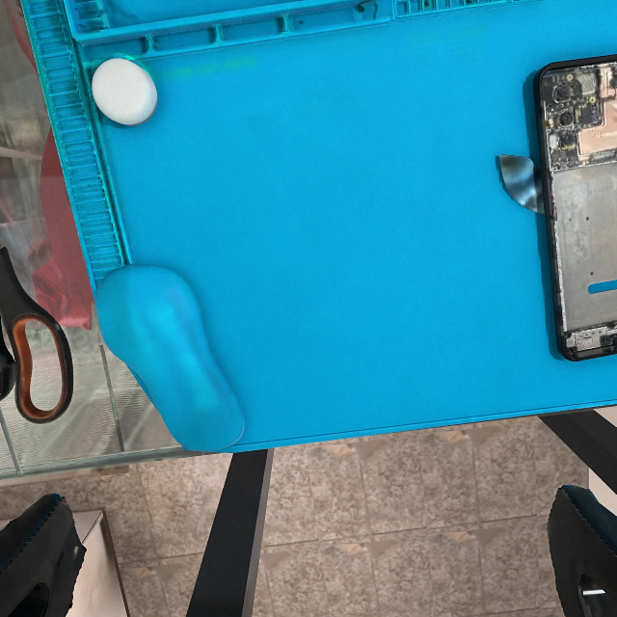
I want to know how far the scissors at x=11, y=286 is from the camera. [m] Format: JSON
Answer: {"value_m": 0.300}
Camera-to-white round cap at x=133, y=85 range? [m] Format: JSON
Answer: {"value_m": 0.267}
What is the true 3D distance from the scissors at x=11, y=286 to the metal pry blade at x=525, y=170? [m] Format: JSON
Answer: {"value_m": 0.307}
